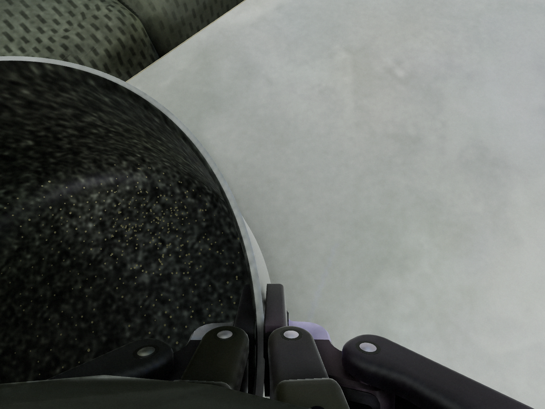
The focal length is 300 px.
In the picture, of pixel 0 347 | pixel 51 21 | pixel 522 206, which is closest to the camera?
pixel 0 347

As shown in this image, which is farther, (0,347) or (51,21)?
(51,21)

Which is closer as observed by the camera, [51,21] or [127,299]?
[127,299]

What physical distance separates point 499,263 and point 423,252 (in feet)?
0.18

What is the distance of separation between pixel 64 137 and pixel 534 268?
0.33 metres

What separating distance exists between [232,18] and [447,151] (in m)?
0.23

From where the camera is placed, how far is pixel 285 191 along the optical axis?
23.1cm

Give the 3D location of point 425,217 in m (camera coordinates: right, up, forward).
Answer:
(0.115, -0.010, 0.225)

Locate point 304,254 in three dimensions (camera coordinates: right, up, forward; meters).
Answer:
(0.023, -0.036, 0.216)

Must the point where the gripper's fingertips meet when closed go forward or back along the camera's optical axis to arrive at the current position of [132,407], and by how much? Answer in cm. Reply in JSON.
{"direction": "back", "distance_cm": 10.3}

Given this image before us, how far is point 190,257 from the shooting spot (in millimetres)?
206

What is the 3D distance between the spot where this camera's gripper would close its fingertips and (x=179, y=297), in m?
0.10

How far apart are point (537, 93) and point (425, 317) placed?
221 millimetres

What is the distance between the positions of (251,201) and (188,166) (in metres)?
0.06

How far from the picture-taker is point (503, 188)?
0.23 m

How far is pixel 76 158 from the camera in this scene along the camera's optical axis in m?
0.21

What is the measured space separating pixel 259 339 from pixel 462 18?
0.35 m

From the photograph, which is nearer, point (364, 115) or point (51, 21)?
point (364, 115)

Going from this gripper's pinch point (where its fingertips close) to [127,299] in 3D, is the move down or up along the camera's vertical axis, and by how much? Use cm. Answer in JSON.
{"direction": "down", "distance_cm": 2.0}

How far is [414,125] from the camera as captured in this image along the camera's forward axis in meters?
0.25

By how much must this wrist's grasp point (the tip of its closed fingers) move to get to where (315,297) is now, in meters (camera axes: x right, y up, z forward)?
(0.033, -0.021, 0.084)

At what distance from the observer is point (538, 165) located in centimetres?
23.8

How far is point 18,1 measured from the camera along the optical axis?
1.014 feet

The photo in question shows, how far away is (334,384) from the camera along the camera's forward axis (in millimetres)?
54

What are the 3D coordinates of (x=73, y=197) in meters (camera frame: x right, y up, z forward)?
(-0.147, 0.005, 0.222)

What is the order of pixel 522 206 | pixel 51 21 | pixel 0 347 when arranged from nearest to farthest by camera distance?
pixel 0 347, pixel 522 206, pixel 51 21

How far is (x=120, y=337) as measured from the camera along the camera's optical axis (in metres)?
0.19
